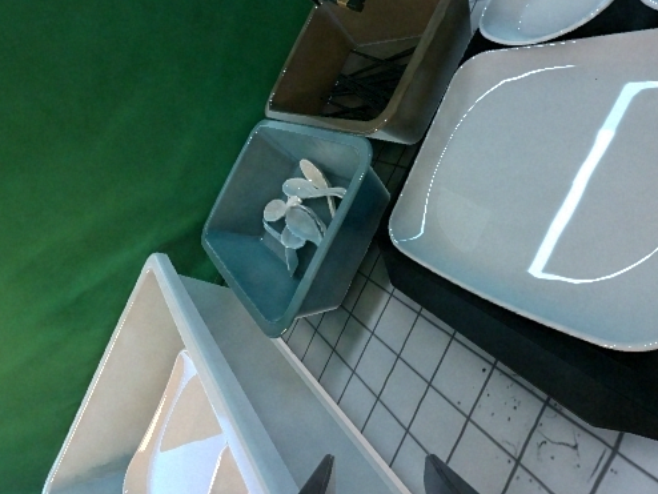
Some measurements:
[INFO] move to the large white plate at (624, 183) in tool frame: 188 mm right; 56 mm up; 152 mm forward.
[INFO] the spot at pixel (409, 172) side relative to gripper (left/right): Right.
[INFO] the spot at pixel (409, 172) ahead of fingertips along the gripper's axis: 286 mm.
[INFO] Hand cam up/down from the tool axis for the spot at pixel (409, 172): Up.
